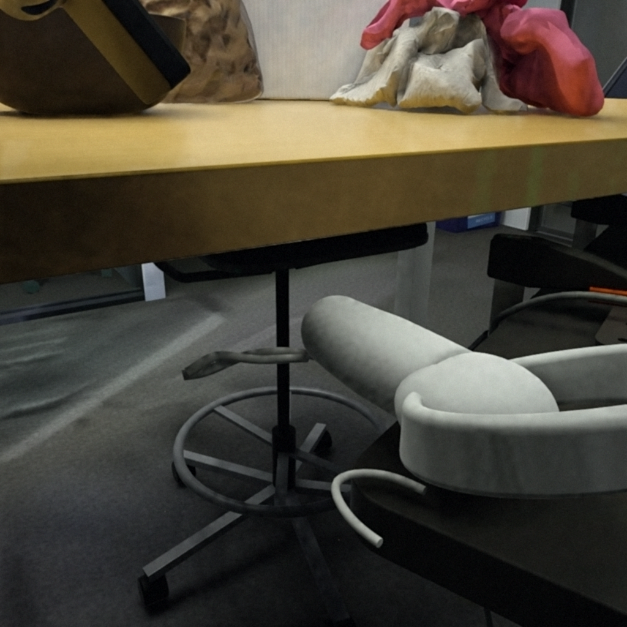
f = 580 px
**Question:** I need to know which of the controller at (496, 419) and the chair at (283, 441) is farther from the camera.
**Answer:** the chair

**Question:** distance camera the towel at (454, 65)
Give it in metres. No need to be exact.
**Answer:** 0.52 metres

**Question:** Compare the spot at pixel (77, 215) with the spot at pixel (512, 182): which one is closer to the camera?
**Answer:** the spot at pixel (77, 215)

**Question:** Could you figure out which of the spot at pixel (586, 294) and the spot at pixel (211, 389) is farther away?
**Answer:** the spot at pixel (211, 389)

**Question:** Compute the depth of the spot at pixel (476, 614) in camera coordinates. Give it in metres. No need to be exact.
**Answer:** 1.19 metres

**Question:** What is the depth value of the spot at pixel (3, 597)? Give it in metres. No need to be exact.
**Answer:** 1.23 metres

